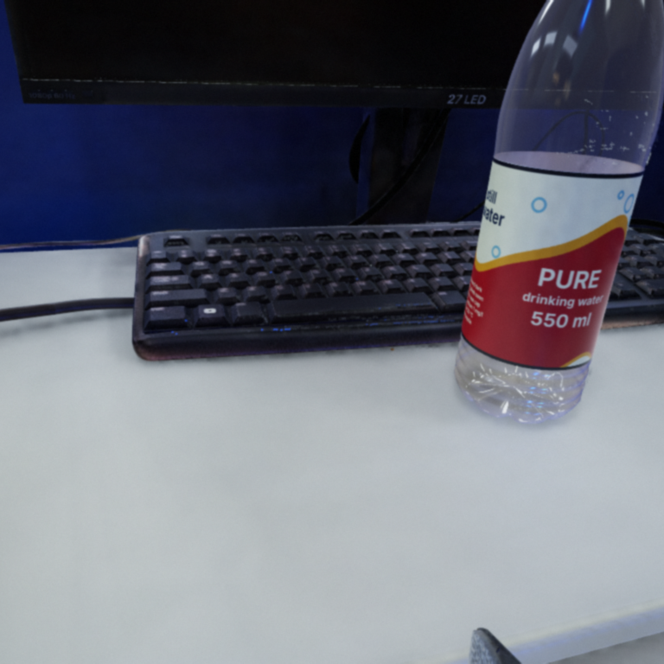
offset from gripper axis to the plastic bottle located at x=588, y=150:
right by 133 millimeters and up by 85 millimeters
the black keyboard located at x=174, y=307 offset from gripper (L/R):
left by 56 millimeters
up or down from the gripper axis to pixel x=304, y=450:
down
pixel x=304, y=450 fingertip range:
164 millimeters
